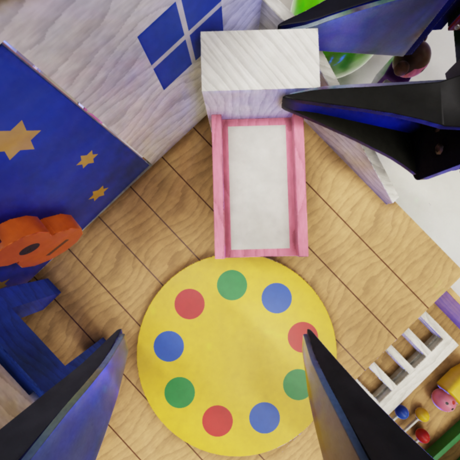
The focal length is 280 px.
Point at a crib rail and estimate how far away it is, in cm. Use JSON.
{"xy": [384, 401], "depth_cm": 22.0}
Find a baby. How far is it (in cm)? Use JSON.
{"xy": [453, 385], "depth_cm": 21.7}
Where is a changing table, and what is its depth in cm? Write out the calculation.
Pixel: (276, 194)
Edges: (257, 118), (261, 256)
Size in the image = sqrt((261 - 257)^2 + (256 - 118)^2) = 138 px
Physical size: about 7.2 cm
Distance = focal length * physical size / size in the image = 280 * 7.2 / 138 = 14.6 cm
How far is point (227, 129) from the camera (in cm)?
14.4
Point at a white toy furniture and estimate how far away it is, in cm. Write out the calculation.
Pixel: (232, 92)
Edges: (201, 81), (320, 78)
Size in the image = sqrt((320 - 201)^2 + (81 - 78)^2) = 119 px
Physical size: about 5.0 cm
Distance = focal length * physical size / size in the image = 280 * 5.0 / 119 = 11.8 cm
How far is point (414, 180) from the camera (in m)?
0.246
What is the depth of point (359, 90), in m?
0.109
